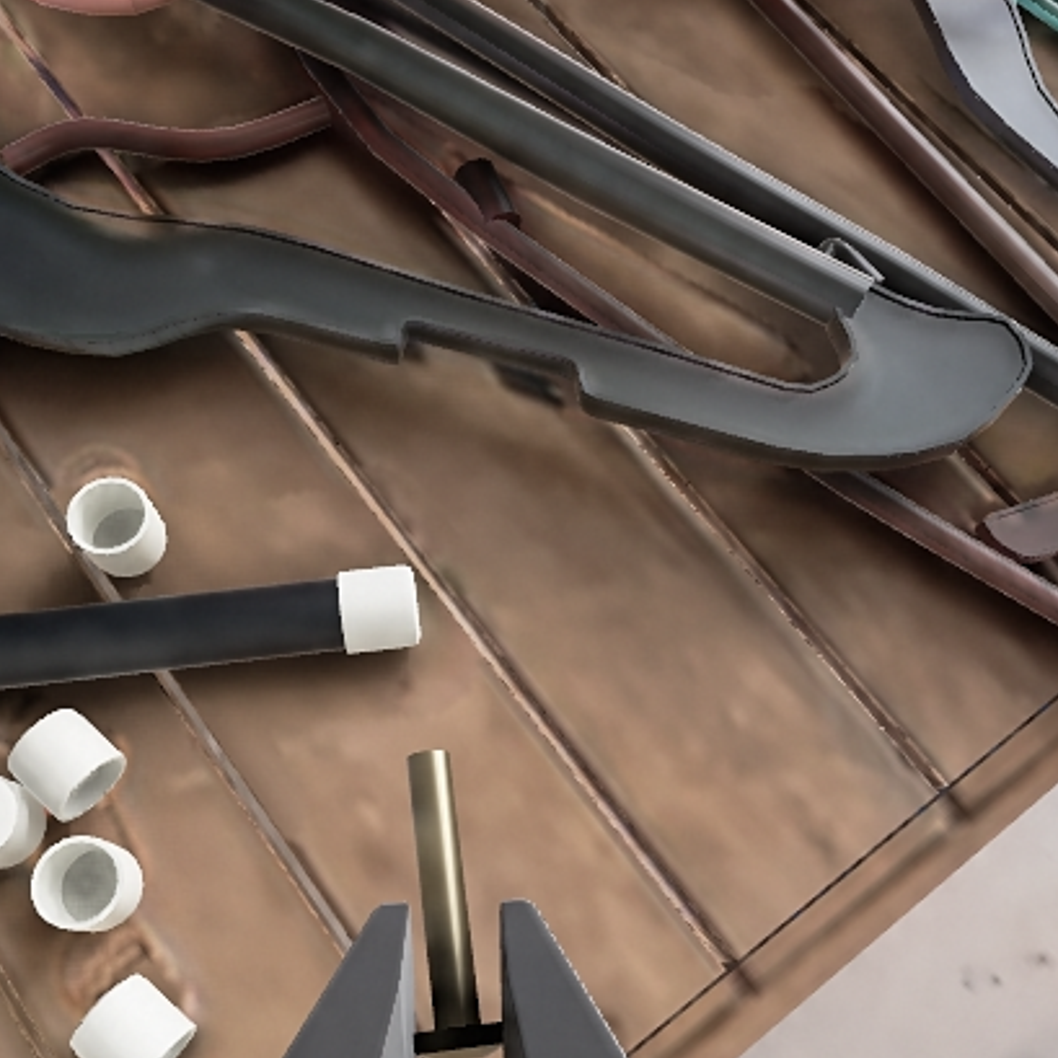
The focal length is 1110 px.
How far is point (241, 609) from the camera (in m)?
0.188
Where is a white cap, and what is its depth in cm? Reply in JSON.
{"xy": [86, 880], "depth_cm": 18.5}
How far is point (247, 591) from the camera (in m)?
0.191
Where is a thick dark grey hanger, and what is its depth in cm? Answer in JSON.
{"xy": [86, 303], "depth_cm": 20.4}
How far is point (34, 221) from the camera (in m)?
0.210
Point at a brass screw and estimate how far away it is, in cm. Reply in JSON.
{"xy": [446, 878], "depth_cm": 11.3}
